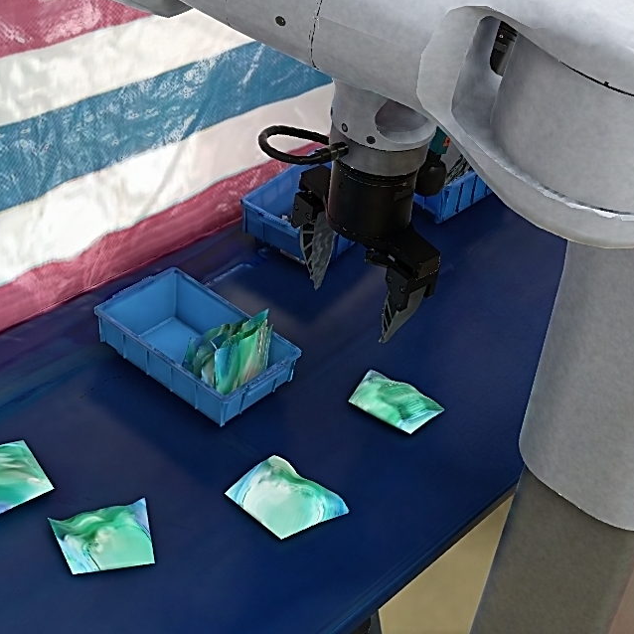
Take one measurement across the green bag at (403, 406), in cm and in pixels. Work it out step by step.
Actual size ≈ 6.7 cm
Opposite edges: (360, 383), (429, 420)
Size in pixels = sqrt((429 - 360)^2 + (420 - 383)^2) = 78 px
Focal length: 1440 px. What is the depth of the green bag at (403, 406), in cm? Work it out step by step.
Depth = focal length * actual size / size in pixels = 1440 * 6.7 / 78 = 123.7 cm
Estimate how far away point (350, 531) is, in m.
1.10
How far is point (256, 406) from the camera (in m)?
1.20
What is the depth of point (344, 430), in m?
1.19
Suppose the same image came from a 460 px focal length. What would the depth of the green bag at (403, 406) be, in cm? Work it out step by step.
Depth = focal length * actual size / size in pixels = 460 * 6.7 / 78 = 39.5 cm
